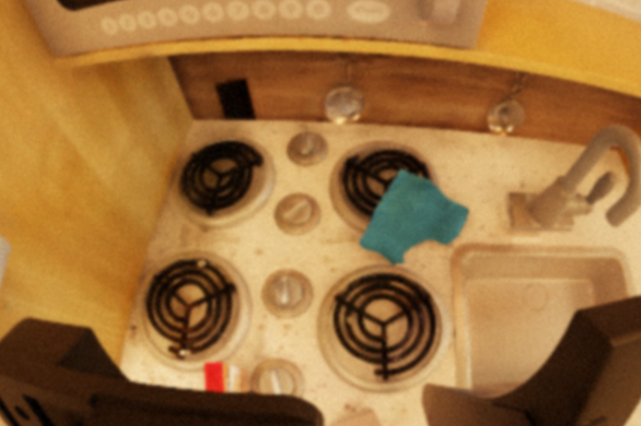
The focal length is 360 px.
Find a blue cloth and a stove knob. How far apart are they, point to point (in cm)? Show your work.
Blue cloth: pixel (402, 206), depth ~ 38.7 cm
Stove knob: pixel (289, 288), depth ~ 35.5 cm
Gap in the image plane ~ 14.3 cm
Depth gap = 38.7 - 35.5 = 3.2 cm
Straight-line distance = sqrt(gap in the image plane**2 + depth gap**2) = sqrt(14.3**2 + 3.2**2) = 14.7 cm
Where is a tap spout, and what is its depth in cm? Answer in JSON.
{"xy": [621, 208], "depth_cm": 25.4}
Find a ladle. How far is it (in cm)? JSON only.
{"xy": [512, 115], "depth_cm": 43.9}
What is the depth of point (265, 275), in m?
0.375
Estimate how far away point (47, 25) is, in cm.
17.5
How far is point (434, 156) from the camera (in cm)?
46.3
